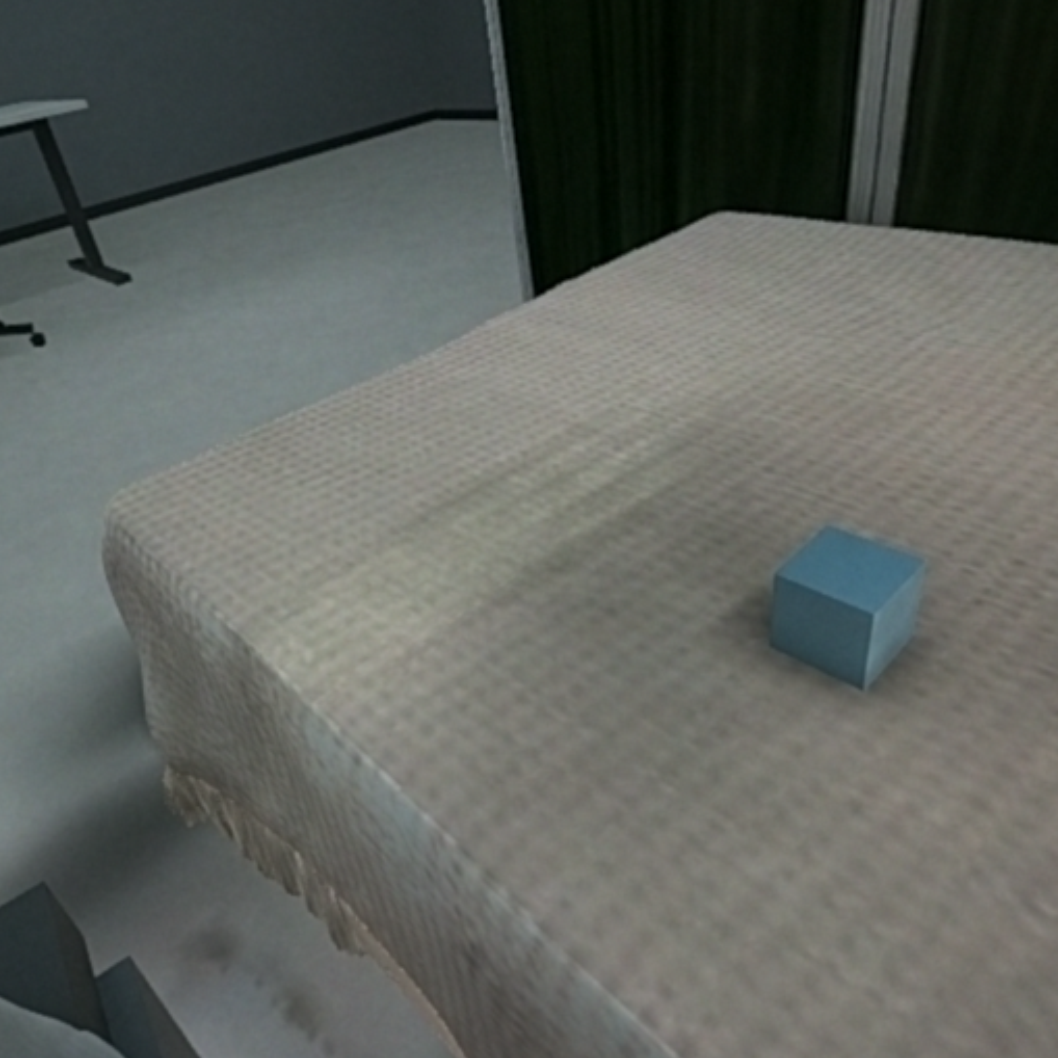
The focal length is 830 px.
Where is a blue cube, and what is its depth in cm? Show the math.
Location: (853, 578)
Opposite edges: (819, 671), (867, 538)
Size in pixels = √((867 − 819)² + (671 − 538)²) = 141 px
Real size ≈ 4.9 cm
Depth = focal length × real size / size in pixels = 830 × 4.9 / 141 = 28.8 cm
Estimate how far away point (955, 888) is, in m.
0.219
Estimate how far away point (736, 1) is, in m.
0.712
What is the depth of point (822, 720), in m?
0.270
